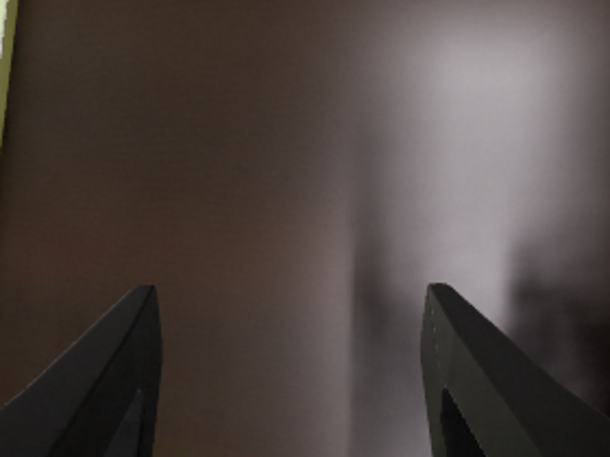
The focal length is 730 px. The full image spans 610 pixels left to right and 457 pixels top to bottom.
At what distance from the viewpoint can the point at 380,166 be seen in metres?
0.187

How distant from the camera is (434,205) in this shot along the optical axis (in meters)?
0.183

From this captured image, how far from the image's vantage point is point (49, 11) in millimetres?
218

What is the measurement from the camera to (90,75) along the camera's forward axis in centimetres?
21.4

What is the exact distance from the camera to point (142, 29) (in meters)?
0.208

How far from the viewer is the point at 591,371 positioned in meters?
0.173

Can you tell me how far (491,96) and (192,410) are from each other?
0.383 feet

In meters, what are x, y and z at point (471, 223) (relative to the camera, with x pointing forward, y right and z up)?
(0.180, 0.041, 0.002)

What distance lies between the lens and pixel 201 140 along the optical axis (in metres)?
0.203

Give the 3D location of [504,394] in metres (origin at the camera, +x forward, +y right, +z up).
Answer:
(0.076, 0.020, -0.016)

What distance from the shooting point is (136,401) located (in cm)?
10.0

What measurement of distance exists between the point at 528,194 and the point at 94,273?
125 millimetres

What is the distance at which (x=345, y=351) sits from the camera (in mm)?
193

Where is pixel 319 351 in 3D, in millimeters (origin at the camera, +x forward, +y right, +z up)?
(195, 3, -31)
